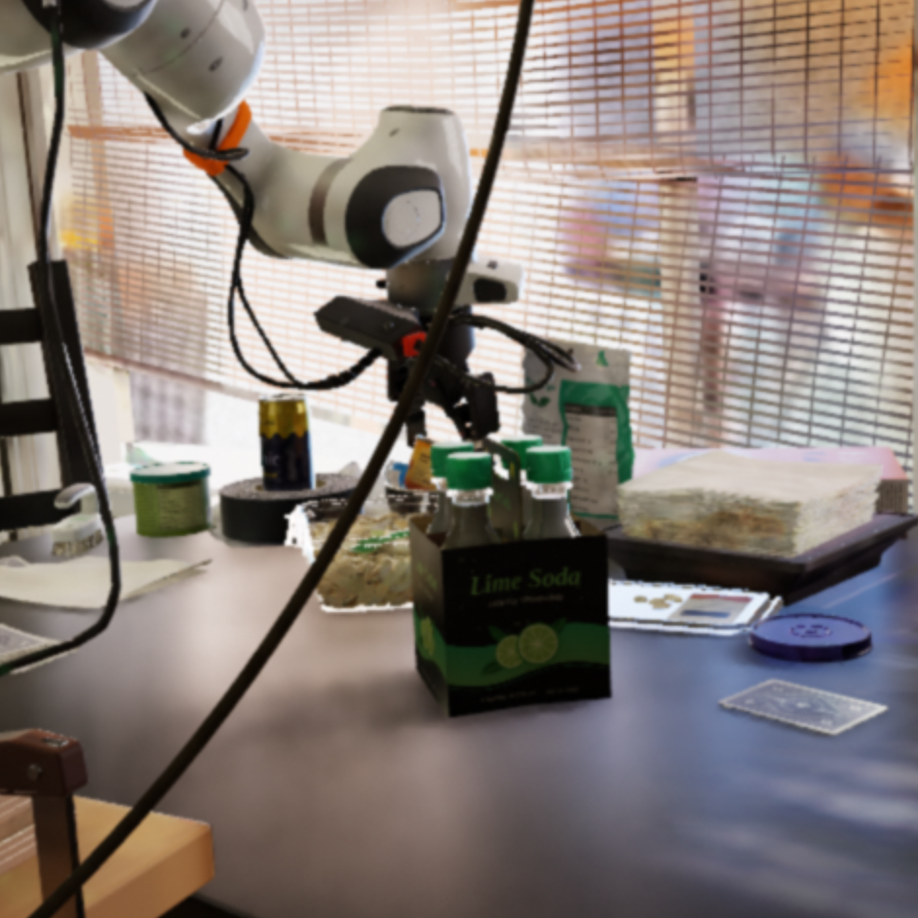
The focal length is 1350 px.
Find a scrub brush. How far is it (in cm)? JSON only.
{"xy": [78, 533], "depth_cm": 140.4}
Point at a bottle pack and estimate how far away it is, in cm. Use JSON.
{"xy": [535, 638], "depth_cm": 88.0}
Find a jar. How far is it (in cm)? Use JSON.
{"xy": [176, 513], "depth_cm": 147.1}
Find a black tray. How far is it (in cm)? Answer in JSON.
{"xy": [821, 564], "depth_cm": 107.0}
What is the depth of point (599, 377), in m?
1.262
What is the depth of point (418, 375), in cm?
31.7
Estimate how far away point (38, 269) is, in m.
1.914
